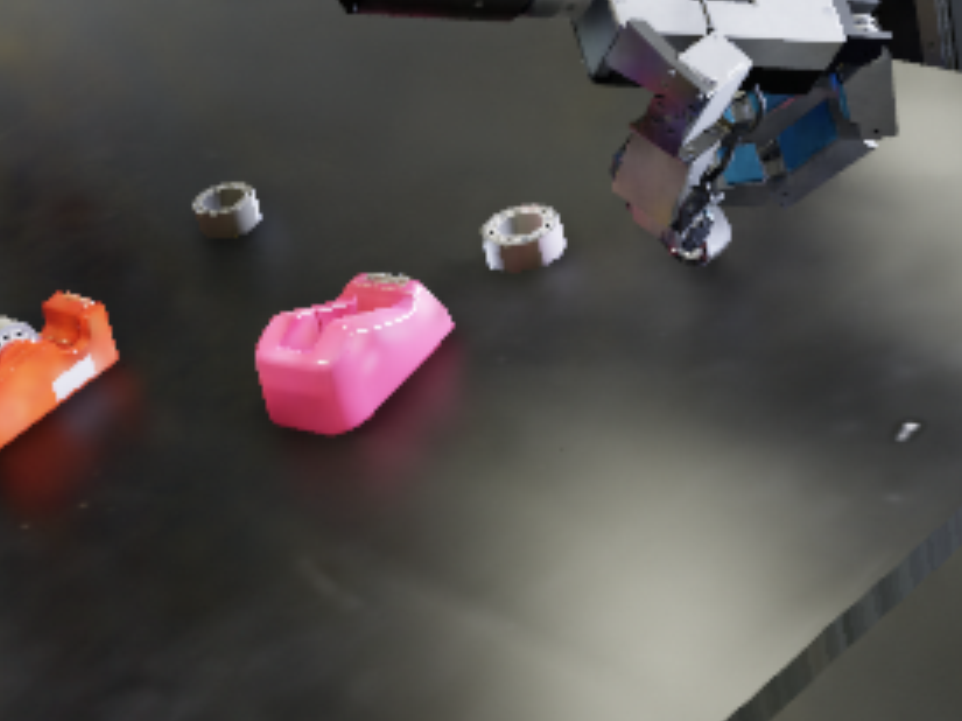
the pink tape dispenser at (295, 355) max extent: 0.1 meters
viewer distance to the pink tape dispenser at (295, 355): 1.3 meters
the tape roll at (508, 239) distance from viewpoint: 1.4 meters
